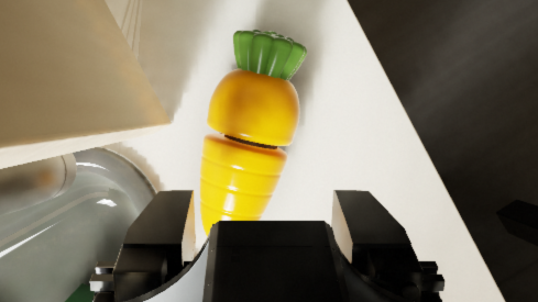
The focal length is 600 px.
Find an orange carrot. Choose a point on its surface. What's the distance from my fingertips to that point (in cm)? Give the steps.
Where the fingertips would meet: at (263, 212), depth ≈ 21.4 cm
Orange carrot: at (252, 163), depth ≈ 23.6 cm
Forward = object depth - fingertip depth = 23.6 - 21.4 = 2.2 cm
Right of the fingertips ≈ -0.4 cm
Down from the fingertips ≈ -1.7 cm
Distance = √(forward² + right² + down²) = √(2.2² + (-0.4)² + (-1.7)²) = 2.8 cm
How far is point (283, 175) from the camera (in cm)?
27.3
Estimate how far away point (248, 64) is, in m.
0.241
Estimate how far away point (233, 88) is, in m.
0.237
